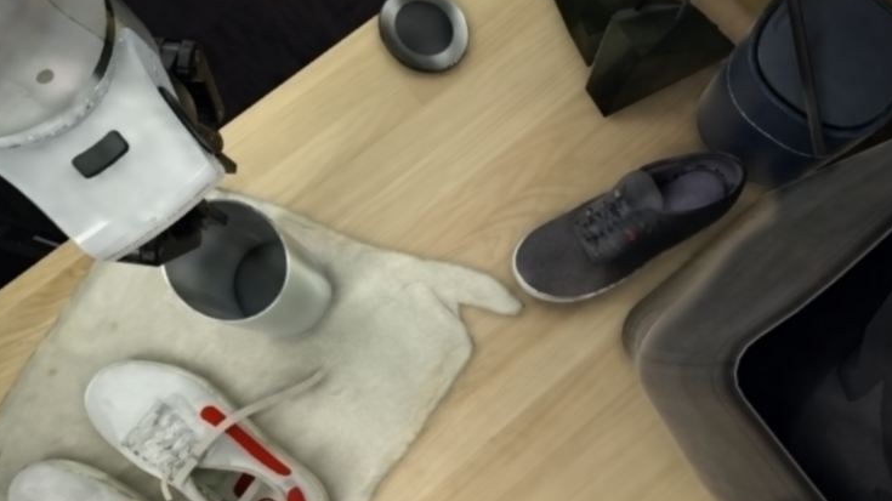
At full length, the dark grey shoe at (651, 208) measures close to 0.22 metres.
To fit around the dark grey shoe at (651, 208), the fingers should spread 0.08 metres.
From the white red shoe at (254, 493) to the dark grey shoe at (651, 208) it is 0.41 metres.
